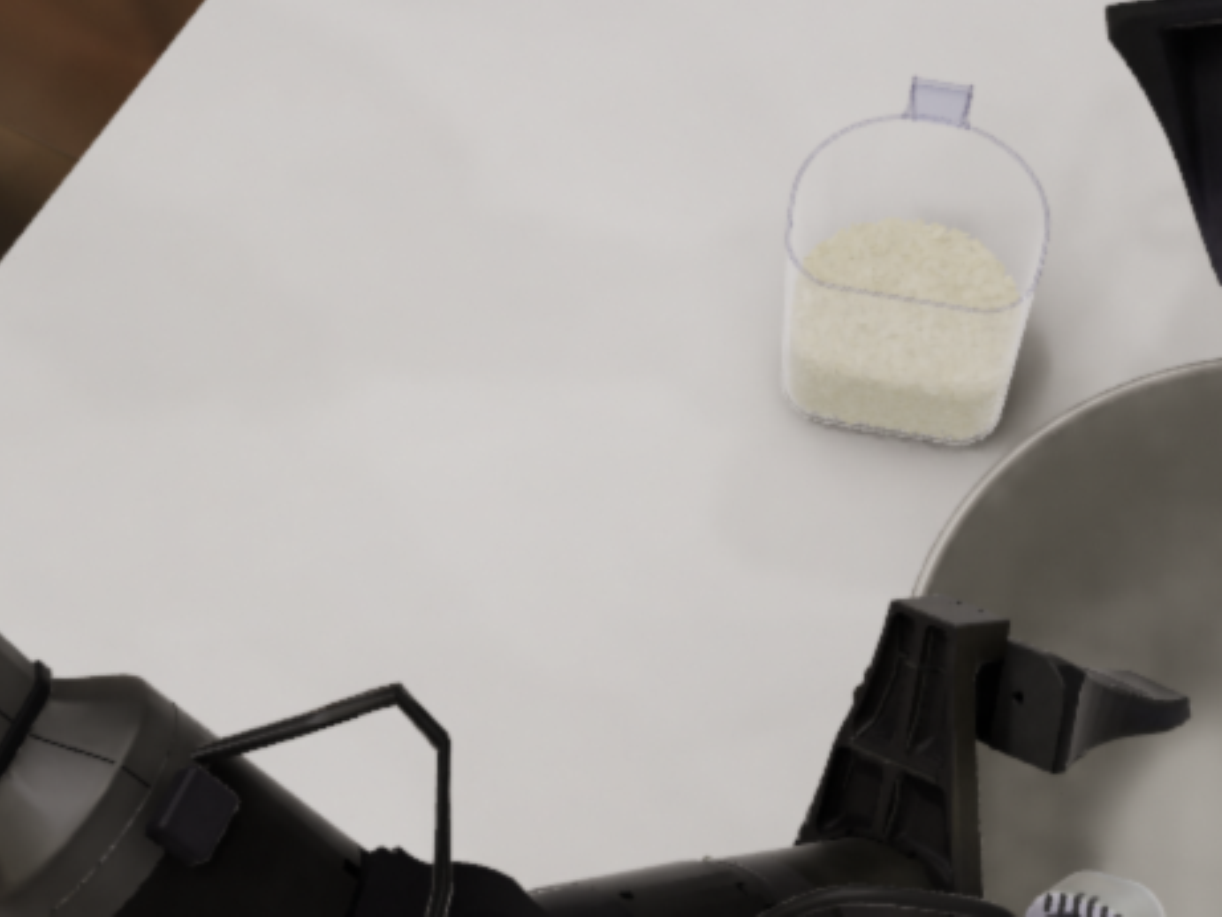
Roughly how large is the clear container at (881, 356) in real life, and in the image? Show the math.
Physical size ≈ 9.9 cm
Opposite edges: (882, 431), (942, 82)
Apparent size = √((942 - 882)² + (431 - 82)²) = 354 px
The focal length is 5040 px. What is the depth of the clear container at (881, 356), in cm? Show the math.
Depth = focal length × physical size / apparent size = 5040 × 9.9 / 354 = 140.9 cm
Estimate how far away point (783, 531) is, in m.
1.389
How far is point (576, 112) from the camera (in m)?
1.465
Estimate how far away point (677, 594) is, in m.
1.377
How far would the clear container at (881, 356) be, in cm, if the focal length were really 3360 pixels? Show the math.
Depth = focal length × physical size / apparent size = 3360 × 9.9 / 354 = 94.0 cm
